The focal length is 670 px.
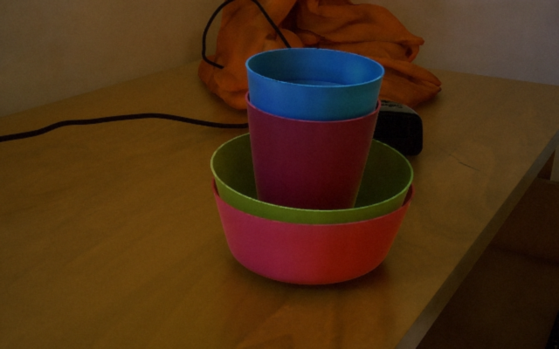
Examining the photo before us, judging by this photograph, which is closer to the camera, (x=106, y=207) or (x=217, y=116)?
(x=106, y=207)

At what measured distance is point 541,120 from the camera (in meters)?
0.68

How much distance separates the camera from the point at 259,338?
334 mm

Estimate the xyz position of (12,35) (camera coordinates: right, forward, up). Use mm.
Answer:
(-276, 693, 144)

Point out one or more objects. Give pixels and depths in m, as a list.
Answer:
- pinkish red bowl (249,233): 0.363 m
- black power cord (246,125): 0.641 m
- blue cup (294,70): 0.408 m

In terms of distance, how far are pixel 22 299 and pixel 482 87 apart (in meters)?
0.61

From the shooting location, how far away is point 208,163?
1.829ft

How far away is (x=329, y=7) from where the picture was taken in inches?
31.17

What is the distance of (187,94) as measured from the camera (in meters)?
0.76

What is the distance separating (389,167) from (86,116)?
36.9 centimetres

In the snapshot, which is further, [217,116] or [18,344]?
[217,116]

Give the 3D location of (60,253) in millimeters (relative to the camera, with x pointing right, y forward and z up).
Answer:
(-135, 412, -49)

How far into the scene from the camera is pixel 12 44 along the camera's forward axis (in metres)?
0.69

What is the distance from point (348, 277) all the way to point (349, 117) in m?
0.09

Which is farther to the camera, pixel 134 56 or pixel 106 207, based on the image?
pixel 134 56

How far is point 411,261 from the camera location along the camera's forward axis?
1.342ft

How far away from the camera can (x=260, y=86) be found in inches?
13.87

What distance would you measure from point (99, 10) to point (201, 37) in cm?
20.4
